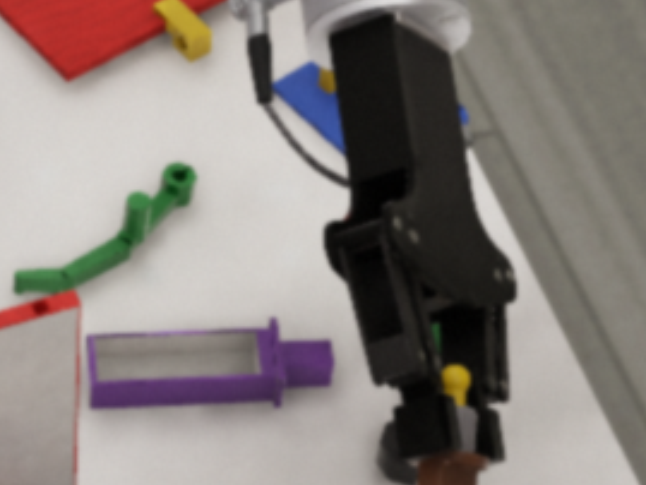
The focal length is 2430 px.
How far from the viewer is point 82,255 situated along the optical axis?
1.021 m

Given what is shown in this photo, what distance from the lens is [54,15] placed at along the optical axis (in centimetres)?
110.7

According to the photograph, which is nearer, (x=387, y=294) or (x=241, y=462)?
(x=387, y=294)

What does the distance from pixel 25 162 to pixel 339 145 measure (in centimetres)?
13.9

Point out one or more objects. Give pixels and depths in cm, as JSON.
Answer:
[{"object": "drawer", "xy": [224, 373], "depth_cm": 100.0}, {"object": "green bent lever", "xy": [150, 214], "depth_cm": 104.0}]

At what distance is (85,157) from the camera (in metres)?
1.070

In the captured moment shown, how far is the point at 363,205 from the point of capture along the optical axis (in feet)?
2.631

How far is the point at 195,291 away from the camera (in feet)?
3.377

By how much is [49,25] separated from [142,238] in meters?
0.128

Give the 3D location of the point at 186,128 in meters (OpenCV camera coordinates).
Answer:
(-0.061, -0.051, 1.086)

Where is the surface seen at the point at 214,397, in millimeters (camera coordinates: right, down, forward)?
(-44, 63, 989)

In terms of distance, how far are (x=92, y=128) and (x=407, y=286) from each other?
33.8cm

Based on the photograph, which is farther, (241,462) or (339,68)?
(241,462)

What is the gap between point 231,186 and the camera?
1.067 m

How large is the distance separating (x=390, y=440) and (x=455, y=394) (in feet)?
0.623

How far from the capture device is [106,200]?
1.056 metres

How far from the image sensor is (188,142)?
108.1 centimetres
